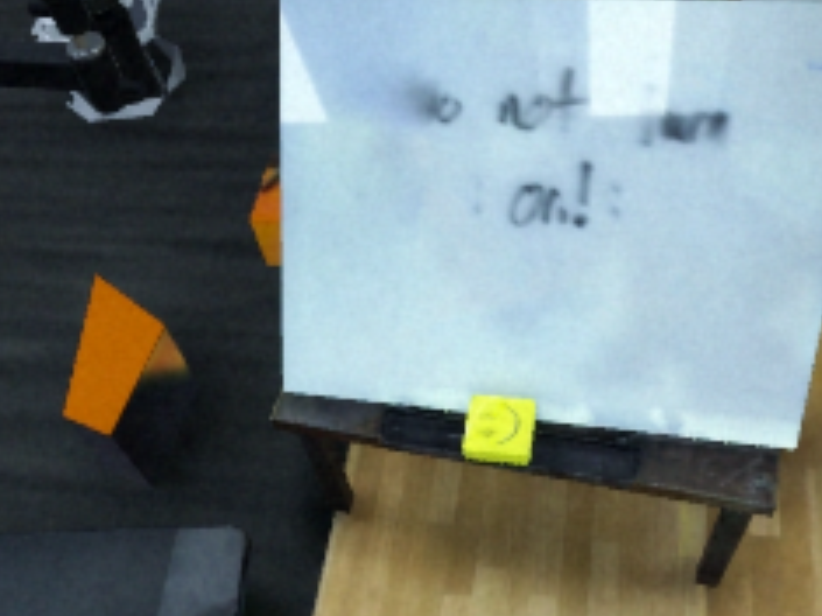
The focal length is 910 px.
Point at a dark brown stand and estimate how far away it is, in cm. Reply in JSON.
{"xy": [711, 484], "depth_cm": 67.6}
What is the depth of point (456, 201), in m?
0.671
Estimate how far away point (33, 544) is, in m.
0.952
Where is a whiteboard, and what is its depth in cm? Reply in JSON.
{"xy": [578, 218], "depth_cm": 65.6}
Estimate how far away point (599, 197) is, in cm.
64.7
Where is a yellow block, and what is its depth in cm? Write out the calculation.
Position in the image: (505, 432)
Edge pixels: (465, 428), (534, 435)
Apparent span = sqrt((534 - 465)^2 + (435 - 428)^2) = 69 px
Physical span ≈ 5.2 cm
Distance = focal length * physical span / apparent span = 910 * 5.2 / 69 = 68.6 cm
